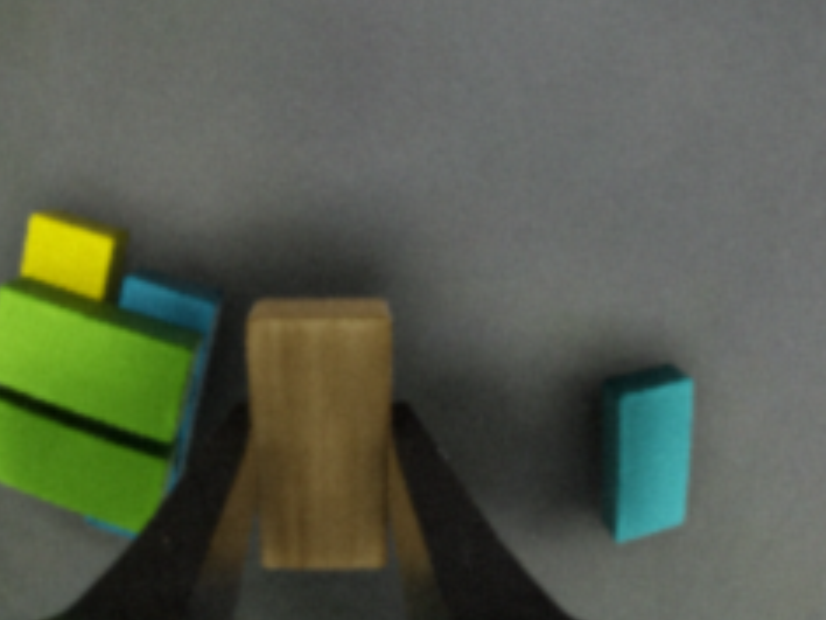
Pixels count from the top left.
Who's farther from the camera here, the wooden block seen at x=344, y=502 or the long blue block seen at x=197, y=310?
The long blue block

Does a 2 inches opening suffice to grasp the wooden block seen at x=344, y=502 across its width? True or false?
True

